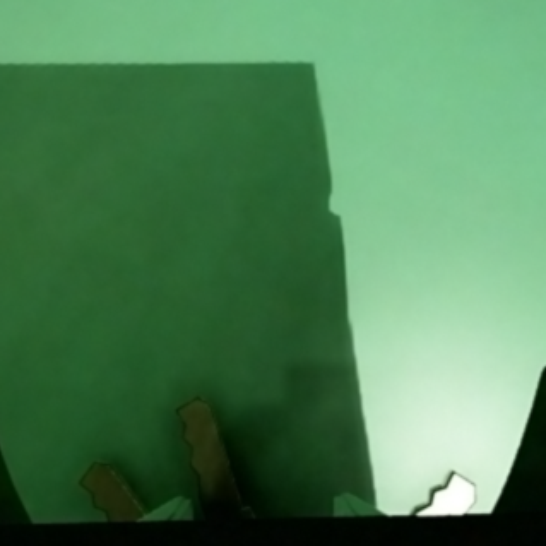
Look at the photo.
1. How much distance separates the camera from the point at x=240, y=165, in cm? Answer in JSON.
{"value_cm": 17.3}
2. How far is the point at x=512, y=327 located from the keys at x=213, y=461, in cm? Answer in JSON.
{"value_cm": 6.0}
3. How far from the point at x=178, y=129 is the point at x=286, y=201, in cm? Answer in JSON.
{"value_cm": 2.5}
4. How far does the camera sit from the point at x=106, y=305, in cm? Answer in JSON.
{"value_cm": 17.2}
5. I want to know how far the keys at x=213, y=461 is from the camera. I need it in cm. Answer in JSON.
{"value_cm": 16.8}
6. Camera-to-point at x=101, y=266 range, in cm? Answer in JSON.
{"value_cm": 17.2}
